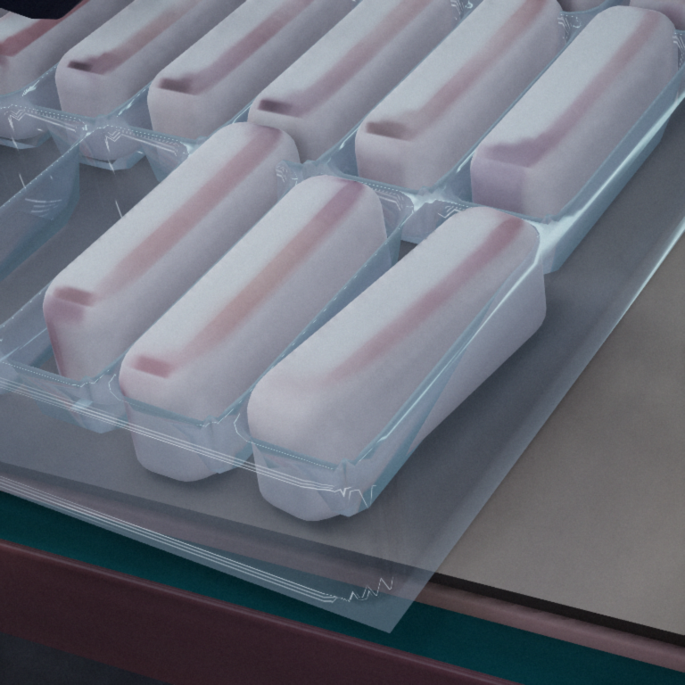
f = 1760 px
<question>Is the point at (622,117) nearer the camera than the point at (677,524), or is it the reverse?</question>
<answer>The point at (677,524).</answer>
<question>Need to know the nearer one: the point at (351,665) or the point at (520,127).</question>
<answer>The point at (351,665).</answer>
<question>I need the actual distance from the point at (534,617) to the point at (677,524), not the on-screen one.</question>
<answer>About 4.5 centimeters.</answer>
